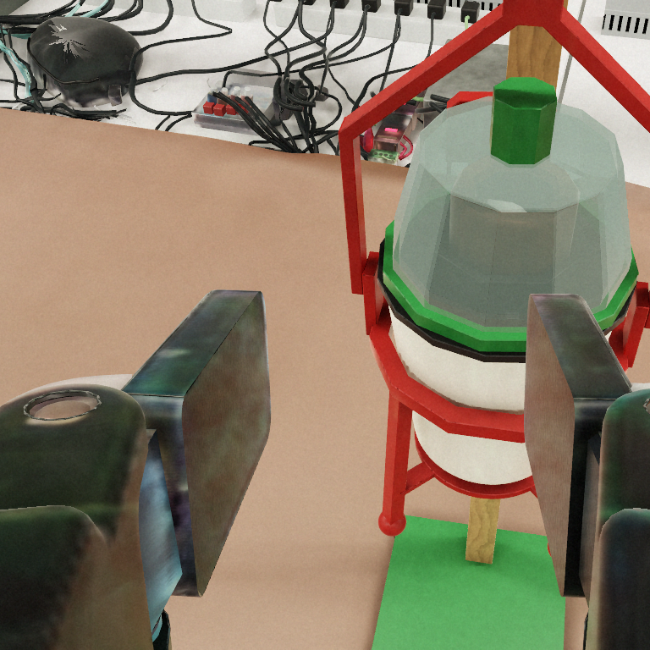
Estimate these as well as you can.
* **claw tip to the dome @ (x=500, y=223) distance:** 0.10 m
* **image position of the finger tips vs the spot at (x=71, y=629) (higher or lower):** Higher
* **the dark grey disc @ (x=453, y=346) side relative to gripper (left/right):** Right
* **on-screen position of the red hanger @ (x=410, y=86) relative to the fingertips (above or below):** Above
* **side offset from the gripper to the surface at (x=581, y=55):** Right: 0.04 m
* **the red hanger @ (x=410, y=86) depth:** 0.21 m
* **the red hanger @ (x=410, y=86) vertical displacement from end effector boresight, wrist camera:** Up: 0.03 m
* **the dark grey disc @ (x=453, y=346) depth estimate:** 0.22 m
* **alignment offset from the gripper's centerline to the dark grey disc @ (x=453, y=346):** Right: 0.01 m and down: 0.04 m
